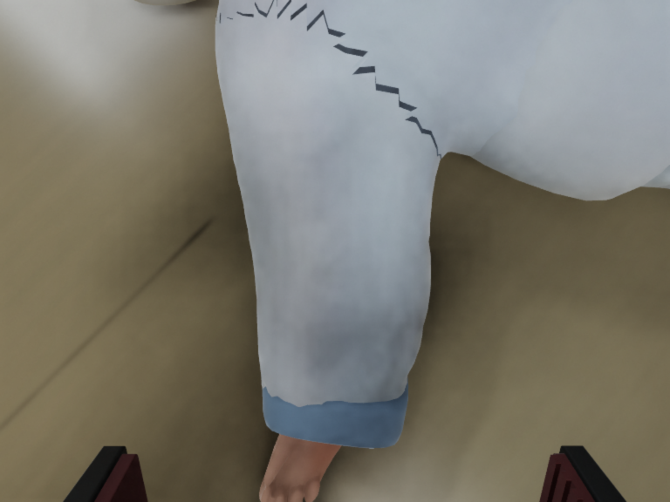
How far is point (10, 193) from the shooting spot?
0.655 feet

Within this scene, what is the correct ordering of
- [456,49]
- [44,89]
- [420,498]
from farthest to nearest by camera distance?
[44,89] → [420,498] → [456,49]

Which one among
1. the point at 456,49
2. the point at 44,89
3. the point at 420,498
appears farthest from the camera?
the point at 44,89

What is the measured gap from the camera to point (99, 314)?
19.2cm

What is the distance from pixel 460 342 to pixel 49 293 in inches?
7.36

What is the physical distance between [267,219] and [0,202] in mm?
153

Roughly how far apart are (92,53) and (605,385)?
28.6cm

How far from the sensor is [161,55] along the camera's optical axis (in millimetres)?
209

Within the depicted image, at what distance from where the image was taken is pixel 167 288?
193 millimetres

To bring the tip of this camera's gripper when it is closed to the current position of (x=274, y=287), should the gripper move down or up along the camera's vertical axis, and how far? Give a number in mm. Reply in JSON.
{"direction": "up", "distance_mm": 36}

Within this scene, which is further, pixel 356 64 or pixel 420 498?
pixel 420 498

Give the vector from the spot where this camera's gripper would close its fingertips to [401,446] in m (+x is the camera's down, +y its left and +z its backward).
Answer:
(0.037, -0.027, -0.076)

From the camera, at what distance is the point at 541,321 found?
0.191 metres

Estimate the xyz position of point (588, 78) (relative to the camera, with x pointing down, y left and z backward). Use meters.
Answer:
(-0.048, -0.070, -0.117)

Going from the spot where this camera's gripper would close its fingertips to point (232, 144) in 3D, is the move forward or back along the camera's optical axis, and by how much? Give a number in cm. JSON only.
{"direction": "forward", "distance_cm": 3.1}

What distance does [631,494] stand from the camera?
18.1 centimetres

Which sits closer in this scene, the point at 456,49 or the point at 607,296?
the point at 456,49

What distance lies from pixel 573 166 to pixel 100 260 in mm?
195

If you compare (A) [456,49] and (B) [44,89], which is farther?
(B) [44,89]

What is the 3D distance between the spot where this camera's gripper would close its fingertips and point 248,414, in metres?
0.091

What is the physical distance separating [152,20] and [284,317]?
0.575 feet

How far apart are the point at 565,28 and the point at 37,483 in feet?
0.841

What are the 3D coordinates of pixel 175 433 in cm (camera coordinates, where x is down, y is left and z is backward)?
(7.9, 6.9, -18.5)

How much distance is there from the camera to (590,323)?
19.1 cm

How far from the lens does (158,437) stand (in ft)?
0.605

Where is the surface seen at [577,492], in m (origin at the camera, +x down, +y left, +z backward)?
(0.046, -0.046, -0.081)

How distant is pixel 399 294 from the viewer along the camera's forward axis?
0.132 meters
